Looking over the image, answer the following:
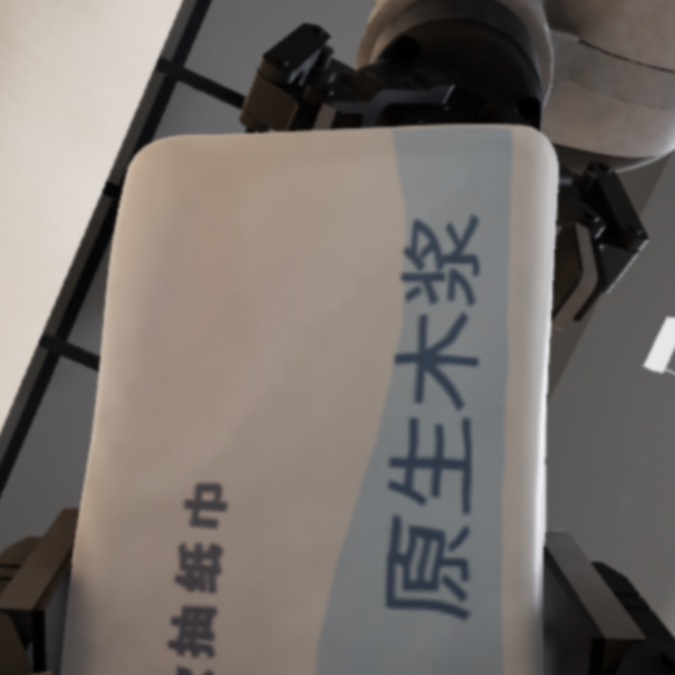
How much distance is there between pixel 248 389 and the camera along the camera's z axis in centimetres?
12.8

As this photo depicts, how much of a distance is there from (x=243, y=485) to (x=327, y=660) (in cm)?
2.5

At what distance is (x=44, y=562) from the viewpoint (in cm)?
12.3

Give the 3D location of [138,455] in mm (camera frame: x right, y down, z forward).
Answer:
(-27, 16, 125)

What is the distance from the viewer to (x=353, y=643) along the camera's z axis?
120mm

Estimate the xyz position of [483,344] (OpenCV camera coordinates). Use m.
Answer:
(0.020, 0.001, 0.131)

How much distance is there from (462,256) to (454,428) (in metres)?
0.025

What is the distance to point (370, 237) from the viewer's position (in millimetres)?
134

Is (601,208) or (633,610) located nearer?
(633,610)

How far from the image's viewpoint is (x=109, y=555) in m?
0.121

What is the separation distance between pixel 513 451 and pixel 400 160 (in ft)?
0.147

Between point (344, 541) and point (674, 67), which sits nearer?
point (344, 541)

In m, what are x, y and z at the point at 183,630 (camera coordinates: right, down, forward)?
(-0.020, 0.038, 0.119)

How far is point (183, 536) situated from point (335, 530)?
0.067 feet

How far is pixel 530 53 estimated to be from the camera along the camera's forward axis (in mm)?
376

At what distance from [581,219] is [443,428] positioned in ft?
0.694

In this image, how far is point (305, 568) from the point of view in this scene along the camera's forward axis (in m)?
0.122

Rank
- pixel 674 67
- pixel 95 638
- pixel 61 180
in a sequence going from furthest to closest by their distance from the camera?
pixel 61 180
pixel 674 67
pixel 95 638

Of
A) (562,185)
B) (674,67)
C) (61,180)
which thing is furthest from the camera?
(61,180)

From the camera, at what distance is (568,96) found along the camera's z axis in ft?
1.568

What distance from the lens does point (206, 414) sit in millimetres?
127

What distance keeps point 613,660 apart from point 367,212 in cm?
6.7

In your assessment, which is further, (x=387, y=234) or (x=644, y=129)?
(x=644, y=129)
